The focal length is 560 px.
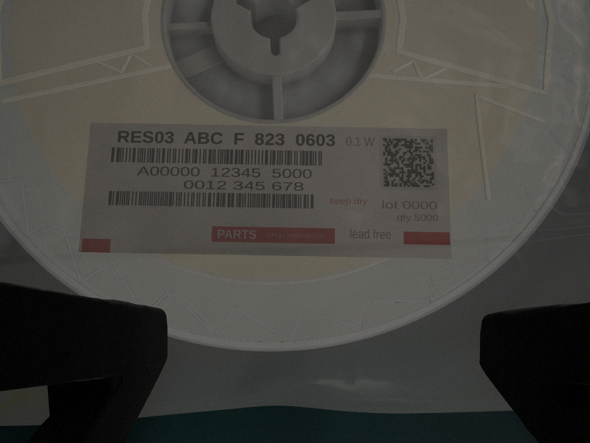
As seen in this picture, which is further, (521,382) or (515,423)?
(515,423)

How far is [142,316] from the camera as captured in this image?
99 mm

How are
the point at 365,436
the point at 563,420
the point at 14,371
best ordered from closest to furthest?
the point at 14,371
the point at 563,420
the point at 365,436

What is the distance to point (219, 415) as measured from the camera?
0.146 metres

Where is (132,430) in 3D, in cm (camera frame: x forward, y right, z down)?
(14.5, -4.2, 5.4)

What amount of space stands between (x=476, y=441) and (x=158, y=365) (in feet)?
0.283

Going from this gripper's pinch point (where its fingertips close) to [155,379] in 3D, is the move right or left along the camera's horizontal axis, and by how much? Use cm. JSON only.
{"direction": "left", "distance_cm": 3.3}

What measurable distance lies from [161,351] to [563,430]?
7.2 centimetres

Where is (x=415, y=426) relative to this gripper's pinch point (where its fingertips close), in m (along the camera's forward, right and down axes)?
(0.036, 0.025, 0.032)

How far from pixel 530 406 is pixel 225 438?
8.0cm

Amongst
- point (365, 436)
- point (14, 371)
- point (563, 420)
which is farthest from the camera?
point (365, 436)

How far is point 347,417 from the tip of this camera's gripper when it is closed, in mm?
47

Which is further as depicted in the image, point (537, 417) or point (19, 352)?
point (537, 417)

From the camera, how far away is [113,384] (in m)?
0.088

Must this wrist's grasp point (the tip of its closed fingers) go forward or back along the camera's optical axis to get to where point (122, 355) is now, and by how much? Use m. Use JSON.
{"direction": "back", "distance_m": 0.019}

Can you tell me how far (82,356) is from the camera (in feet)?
0.250

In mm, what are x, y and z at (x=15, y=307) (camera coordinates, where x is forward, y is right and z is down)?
(60, -30, 9)

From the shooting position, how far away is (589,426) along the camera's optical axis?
82 millimetres

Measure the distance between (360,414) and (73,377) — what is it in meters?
0.090

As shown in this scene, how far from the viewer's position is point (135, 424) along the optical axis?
145mm

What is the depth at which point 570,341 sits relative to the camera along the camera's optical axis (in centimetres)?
8.3

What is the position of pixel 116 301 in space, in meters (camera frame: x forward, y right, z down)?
(0.090, -0.028, 0.013)

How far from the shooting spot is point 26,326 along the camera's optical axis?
2.45 inches

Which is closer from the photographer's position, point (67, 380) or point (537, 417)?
point (67, 380)

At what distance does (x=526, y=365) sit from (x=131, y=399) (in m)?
0.067

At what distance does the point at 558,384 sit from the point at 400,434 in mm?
66

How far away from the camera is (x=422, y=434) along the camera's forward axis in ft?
0.475
